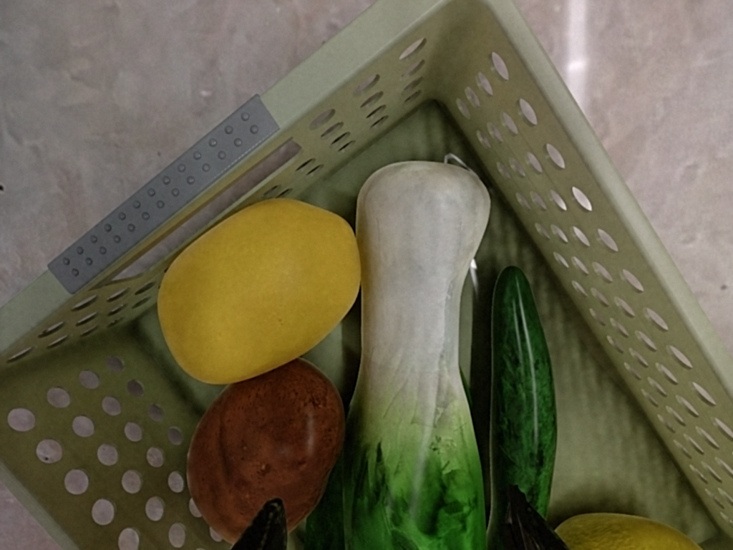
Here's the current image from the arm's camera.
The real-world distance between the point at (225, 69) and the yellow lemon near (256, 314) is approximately 12.4 centimeters.
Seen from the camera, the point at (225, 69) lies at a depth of 18.5 centimeters.
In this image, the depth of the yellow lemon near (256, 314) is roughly 12.8 centimeters.
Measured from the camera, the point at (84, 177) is 19.9 centimeters away.
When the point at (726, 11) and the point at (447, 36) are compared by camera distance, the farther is the point at (726, 11).
